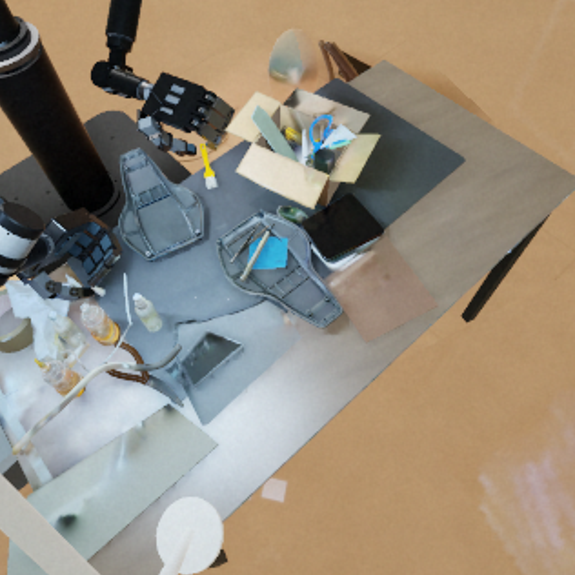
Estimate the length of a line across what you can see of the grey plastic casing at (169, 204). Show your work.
Physical size: about 17.4 cm
Endpoints: (126, 204), (201, 204)
Apparent size = 201 - 126 = 75 px
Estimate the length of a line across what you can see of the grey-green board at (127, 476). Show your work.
Physical size: about 12.6 cm
Endpoints: (101, 447), (150, 503)
Apparent size = sqrt((150 - 101)^2 + (503 - 447)^2) = 74 px
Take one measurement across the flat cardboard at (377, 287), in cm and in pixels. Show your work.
Physical size: about 15.9 cm
Endpoints: (356, 256), (402, 324)
Apparent size = sqrt((402 - 356)^2 + (324 - 256)^2) = 82 px
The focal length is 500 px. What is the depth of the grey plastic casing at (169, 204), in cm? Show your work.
Depth = focal length * physical size / apparent size = 500 * 17.4 / 75 = 116.0 cm
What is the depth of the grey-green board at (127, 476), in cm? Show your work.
Depth = focal length * physical size / apparent size = 500 * 12.6 / 74 = 85.1 cm
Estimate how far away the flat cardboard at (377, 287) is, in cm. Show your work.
Depth = focal length * physical size / apparent size = 500 * 15.9 / 82 = 97.0 cm
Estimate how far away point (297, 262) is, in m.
1.017
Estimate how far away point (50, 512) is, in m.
0.807
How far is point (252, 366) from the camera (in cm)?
90.8
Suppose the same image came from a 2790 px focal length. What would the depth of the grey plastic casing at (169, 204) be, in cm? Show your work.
Depth = focal length * physical size / apparent size = 2790 * 17.4 / 75 = 647.3 cm
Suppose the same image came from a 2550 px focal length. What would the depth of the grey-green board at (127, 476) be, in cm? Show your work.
Depth = focal length * physical size / apparent size = 2550 * 12.6 / 74 = 434.2 cm
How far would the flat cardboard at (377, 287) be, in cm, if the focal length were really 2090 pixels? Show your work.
Depth = focal length * physical size / apparent size = 2090 * 15.9 / 82 = 405.3 cm
